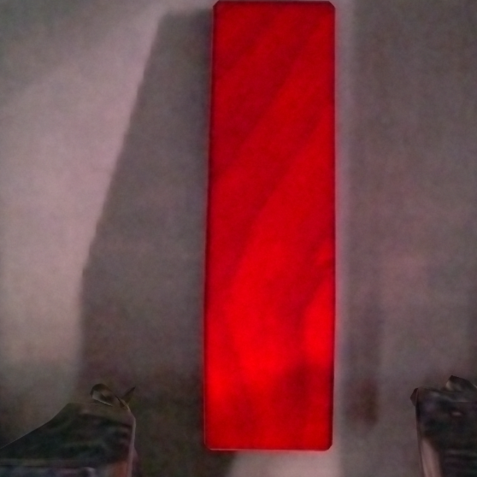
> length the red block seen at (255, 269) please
The physical length of the red block seen at (255, 269) comes to roughly 2.0 inches.
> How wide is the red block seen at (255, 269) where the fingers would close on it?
Side to side, the width of the red block seen at (255, 269) is about 0.5 inches.
